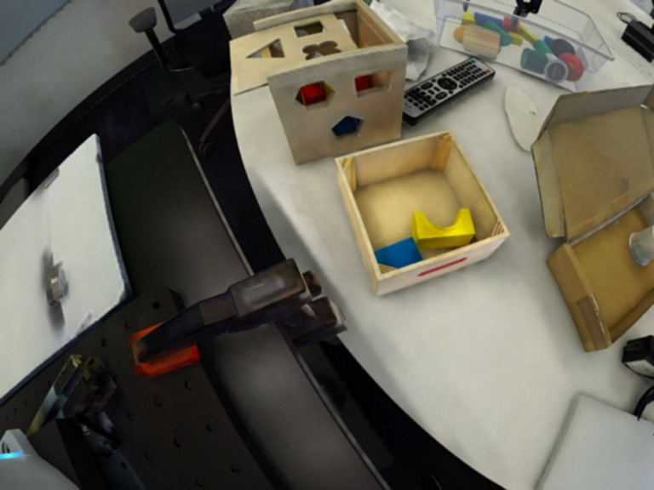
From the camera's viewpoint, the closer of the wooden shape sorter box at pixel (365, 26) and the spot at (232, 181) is the wooden shape sorter box at pixel (365, 26).
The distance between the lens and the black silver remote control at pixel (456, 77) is 15.1 inches.
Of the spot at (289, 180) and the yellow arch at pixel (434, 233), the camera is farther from the spot at (289, 180).
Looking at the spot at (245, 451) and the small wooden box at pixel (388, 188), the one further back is the small wooden box at pixel (388, 188).
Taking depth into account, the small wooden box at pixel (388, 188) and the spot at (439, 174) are 2.6 inches apart.
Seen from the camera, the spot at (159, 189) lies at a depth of 8.1 inches.
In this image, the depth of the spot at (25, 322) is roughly 6.7 inches.
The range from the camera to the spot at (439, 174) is 13.6 inches.
